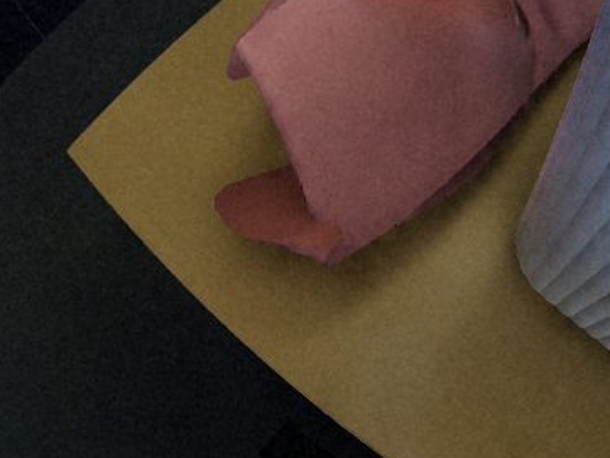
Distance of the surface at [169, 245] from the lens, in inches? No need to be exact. 8
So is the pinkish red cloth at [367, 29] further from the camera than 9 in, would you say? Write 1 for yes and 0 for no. 0
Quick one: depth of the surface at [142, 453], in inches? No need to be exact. 38
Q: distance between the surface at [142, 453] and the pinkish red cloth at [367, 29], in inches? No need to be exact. 42
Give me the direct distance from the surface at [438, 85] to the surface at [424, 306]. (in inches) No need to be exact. 3
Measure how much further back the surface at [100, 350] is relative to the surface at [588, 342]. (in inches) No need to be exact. 36
